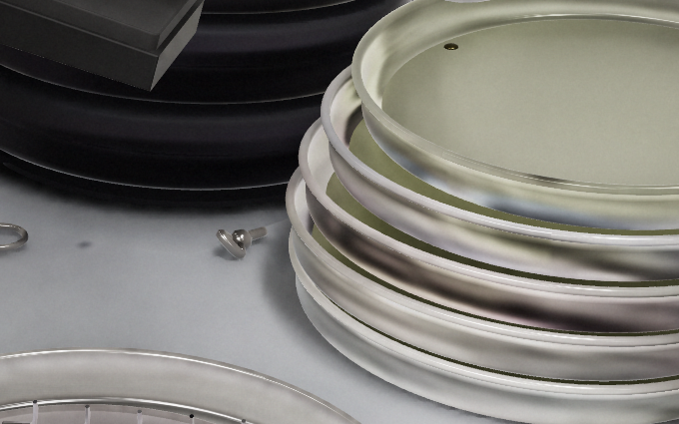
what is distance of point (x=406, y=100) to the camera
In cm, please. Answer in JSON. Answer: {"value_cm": 47.1}
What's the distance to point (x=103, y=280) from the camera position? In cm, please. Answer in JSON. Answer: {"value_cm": 47.0}
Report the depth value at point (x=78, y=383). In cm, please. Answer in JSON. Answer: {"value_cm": 40.8}
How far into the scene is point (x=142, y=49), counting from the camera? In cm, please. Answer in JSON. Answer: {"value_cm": 26.2}
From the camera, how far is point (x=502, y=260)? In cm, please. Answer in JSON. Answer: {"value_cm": 40.8}
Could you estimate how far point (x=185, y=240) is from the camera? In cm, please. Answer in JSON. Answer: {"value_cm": 49.7}
